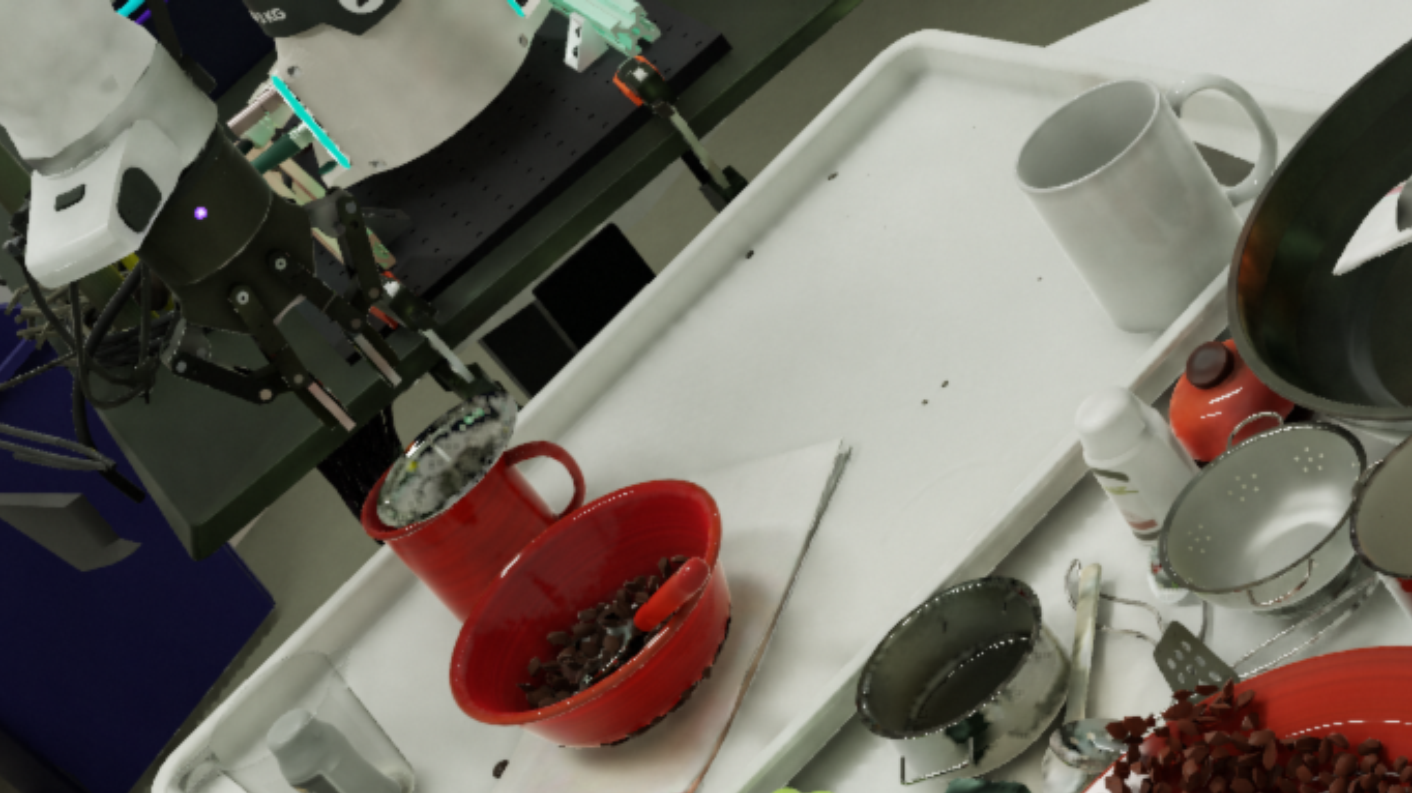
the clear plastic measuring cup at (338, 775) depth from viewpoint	5.1 feet
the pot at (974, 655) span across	0.3 feet
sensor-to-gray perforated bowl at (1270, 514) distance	4.4 feet
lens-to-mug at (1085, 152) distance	5.0 feet
